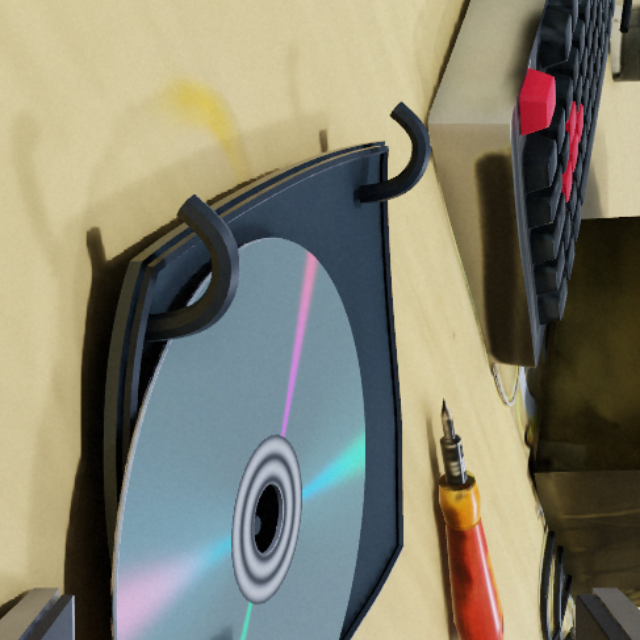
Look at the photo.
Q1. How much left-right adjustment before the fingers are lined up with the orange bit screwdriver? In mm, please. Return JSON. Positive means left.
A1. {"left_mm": -52}

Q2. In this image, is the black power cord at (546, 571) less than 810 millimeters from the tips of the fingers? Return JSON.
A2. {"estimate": true}

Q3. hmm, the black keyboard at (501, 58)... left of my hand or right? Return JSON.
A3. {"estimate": "right"}

